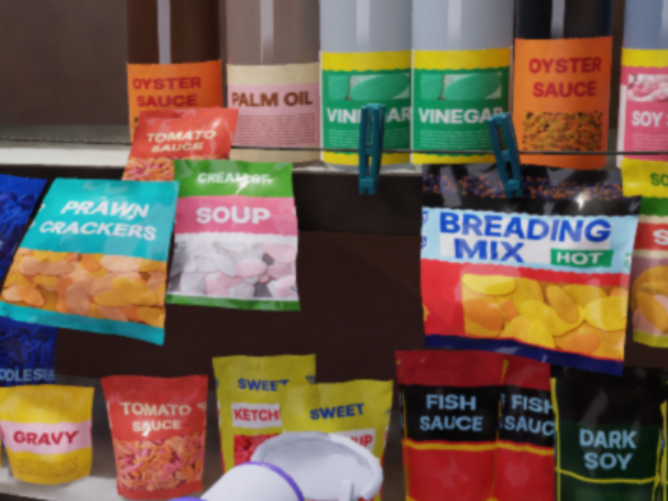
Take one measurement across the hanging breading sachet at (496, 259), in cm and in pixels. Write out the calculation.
True size ≈ 13.3 cm
Edge pixels: (422, 251), (629, 274)
Size in the image = √((629 - 422)² + (274 - 251)²) = 208 px
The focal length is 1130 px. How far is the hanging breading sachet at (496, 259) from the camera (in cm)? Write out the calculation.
Distance = focal length × true size / size in the image = 1130 × 13.3 / 208 = 72.3 cm
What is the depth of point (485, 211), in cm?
74.8
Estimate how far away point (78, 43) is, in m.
1.20
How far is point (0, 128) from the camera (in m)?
1.22
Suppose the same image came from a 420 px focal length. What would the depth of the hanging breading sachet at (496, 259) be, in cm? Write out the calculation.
Distance = focal length × true size / size in the image = 420 × 13.3 / 208 = 26.9 cm
